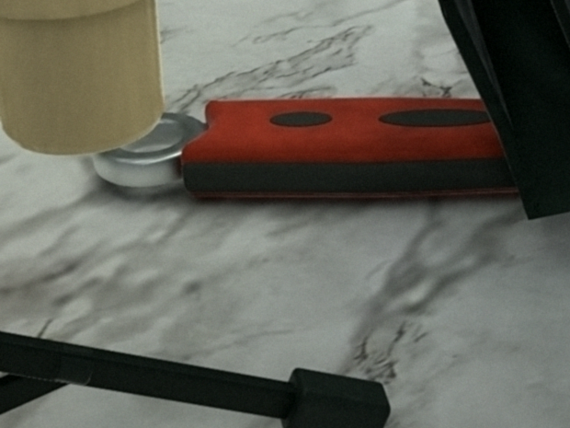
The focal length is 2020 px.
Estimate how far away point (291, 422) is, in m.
0.387
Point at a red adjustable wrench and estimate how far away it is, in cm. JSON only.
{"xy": [296, 145], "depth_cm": 48.7}
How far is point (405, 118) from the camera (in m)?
0.494
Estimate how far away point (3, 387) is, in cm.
37.1
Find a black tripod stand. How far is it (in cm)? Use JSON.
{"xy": [57, 365], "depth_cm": 37.1}
